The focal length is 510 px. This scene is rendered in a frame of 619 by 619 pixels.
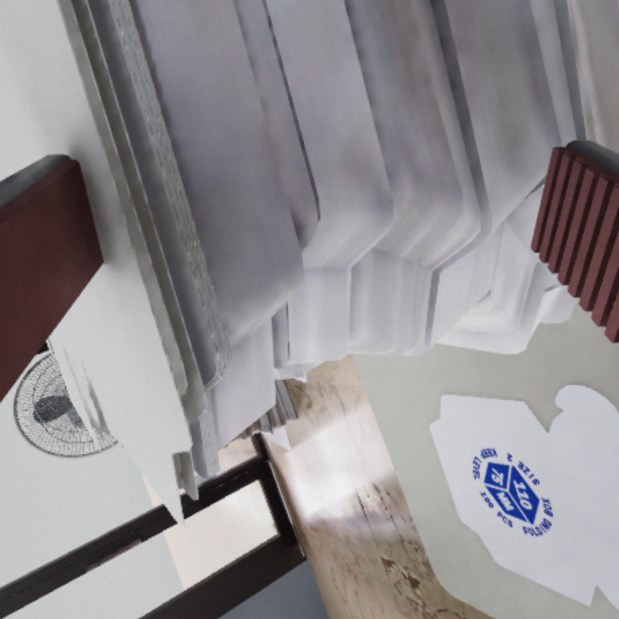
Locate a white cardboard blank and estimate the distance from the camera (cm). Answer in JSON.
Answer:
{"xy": [50, 99], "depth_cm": 9.0}

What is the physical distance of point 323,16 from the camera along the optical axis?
0.09m

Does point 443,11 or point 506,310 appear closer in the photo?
point 443,11

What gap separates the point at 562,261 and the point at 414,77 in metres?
0.05

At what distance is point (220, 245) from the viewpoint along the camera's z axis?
8.4cm

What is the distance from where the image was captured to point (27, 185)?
0.250ft

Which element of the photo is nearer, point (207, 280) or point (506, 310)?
point (207, 280)

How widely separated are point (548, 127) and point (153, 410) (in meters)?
0.11

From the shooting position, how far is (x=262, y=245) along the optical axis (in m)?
0.09

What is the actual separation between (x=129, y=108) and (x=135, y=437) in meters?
0.09

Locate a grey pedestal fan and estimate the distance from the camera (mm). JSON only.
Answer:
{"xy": [43, 414], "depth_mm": 1749}

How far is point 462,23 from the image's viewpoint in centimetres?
11.0

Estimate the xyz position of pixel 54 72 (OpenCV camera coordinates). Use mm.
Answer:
(-41, -38, 80)

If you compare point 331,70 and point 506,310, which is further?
point 506,310

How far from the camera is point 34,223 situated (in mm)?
72

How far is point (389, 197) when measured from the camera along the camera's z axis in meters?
0.10

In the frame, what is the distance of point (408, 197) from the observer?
4.23 inches

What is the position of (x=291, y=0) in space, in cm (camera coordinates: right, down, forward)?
(-0.3, -5.6, 9.0)

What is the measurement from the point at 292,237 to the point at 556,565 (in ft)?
1.46
